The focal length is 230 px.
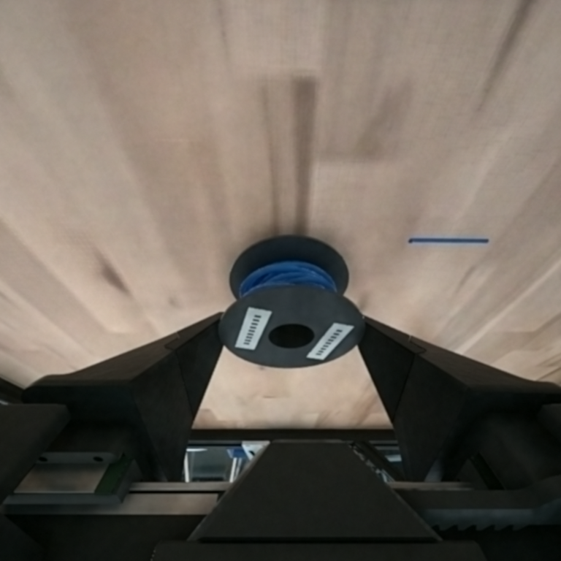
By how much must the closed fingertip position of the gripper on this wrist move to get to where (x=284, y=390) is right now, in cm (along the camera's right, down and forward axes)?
(0.0, 12.7, 18.0)

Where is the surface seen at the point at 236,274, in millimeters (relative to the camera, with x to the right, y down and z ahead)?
(-25, -4, 133)

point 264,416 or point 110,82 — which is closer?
point 110,82

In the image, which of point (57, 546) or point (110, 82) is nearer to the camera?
point (57, 546)

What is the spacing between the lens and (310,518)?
0.120 ft

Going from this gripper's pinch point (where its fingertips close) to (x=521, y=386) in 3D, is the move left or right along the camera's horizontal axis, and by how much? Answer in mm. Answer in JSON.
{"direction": "right", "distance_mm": 55}

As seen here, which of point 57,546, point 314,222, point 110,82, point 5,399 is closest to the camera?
point 57,546

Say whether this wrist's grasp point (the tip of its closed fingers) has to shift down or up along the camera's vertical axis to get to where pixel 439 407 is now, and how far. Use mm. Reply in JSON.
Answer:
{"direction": "down", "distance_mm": 17}

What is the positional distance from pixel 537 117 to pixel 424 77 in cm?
5.5

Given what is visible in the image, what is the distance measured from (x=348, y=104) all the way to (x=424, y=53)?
0.094ft

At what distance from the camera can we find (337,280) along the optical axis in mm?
137

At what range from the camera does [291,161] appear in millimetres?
111

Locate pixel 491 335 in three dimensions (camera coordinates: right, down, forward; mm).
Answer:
(197, 51, 219)

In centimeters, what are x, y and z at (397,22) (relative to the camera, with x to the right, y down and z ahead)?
(4.0, -8.8, 8.0)

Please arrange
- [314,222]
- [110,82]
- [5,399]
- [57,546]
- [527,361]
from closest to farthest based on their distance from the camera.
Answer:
[57,546] → [110,82] → [314,222] → [527,361] → [5,399]

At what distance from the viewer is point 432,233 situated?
0.139 metres

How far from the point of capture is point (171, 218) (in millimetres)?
132

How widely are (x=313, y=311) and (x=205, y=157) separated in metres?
0.087

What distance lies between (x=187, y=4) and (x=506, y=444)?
0.154m

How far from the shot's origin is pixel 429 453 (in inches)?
2.88

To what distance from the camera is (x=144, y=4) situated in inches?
3.02

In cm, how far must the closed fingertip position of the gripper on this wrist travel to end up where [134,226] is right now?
10.3

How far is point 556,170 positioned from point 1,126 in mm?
255

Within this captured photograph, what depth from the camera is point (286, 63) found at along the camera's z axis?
0.286 feet

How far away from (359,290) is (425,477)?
114mm

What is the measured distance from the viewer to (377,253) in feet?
0.491
